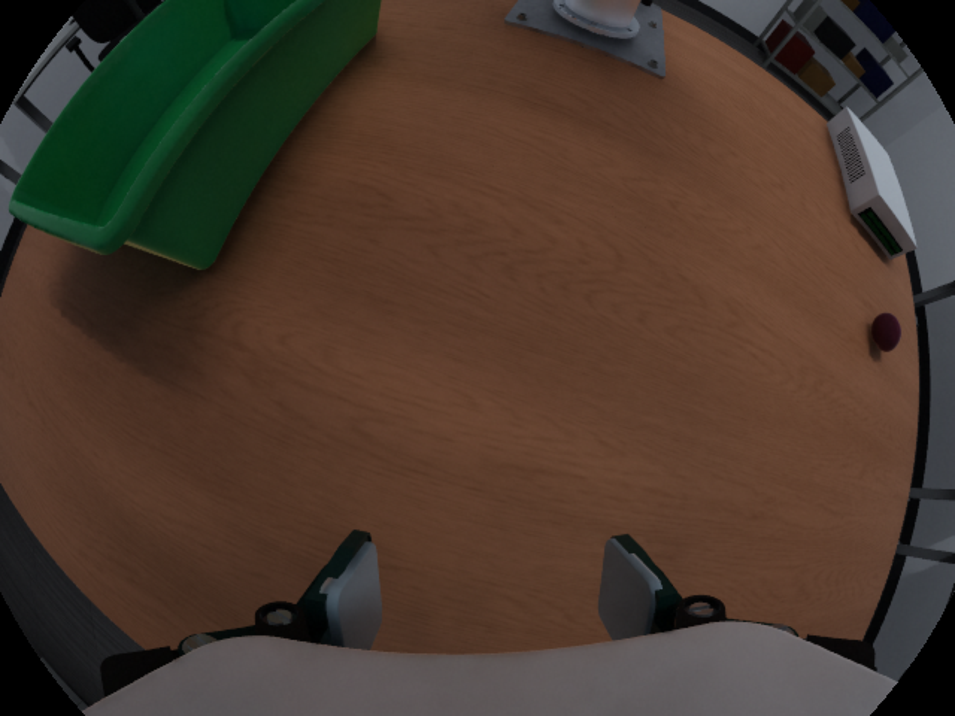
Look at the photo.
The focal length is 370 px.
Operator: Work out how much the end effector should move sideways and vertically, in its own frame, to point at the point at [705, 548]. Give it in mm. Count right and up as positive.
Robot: 196, -79
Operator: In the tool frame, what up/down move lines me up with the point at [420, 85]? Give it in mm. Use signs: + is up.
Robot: 369
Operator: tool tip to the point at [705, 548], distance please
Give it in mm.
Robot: 254
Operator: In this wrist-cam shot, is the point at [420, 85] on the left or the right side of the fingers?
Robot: left
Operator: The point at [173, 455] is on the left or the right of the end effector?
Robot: left
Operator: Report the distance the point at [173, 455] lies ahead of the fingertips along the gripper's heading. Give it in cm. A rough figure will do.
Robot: 11
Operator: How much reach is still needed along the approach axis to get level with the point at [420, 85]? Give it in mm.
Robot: 155
